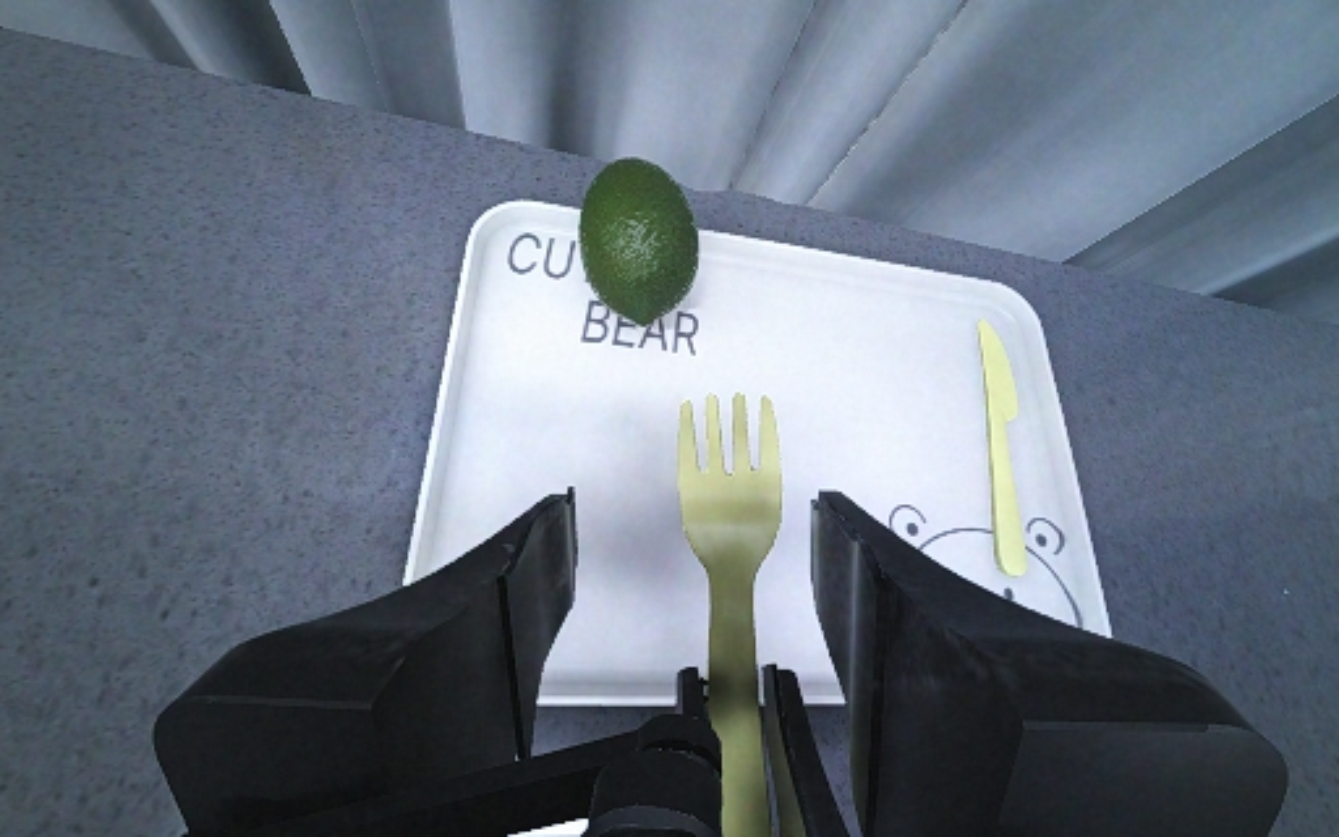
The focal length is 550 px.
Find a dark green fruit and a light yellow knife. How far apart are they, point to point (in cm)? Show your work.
Dark green fruit: pixel (615, 244), depth ≈ 26.7 cm
Light yellow knife: pixel (997, 466), depth ≈ 33.6 cm
Offset in the image plane ≈ 25.3 cm
Depth offset = 33.6 - 26.7 = 6.9 cm
Straight-line distance = sqrt(offset in the image plane^2 + depth offset^2) = sqrt(25.3^2 + 6.9^2) = 26.2 cm
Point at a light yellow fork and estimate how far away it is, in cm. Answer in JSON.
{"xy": [730, 529], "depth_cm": 14.7}
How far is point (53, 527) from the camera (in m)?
0.23
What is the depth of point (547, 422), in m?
0.29
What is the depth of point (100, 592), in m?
0.23
